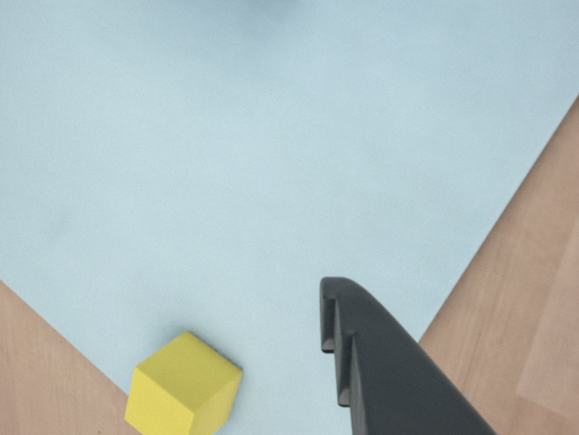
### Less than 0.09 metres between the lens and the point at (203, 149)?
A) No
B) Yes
A) No

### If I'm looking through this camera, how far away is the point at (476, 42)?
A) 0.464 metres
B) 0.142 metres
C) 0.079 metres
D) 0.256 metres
B) 0.142 metres

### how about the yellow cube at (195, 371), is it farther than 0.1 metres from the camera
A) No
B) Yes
B) Yes

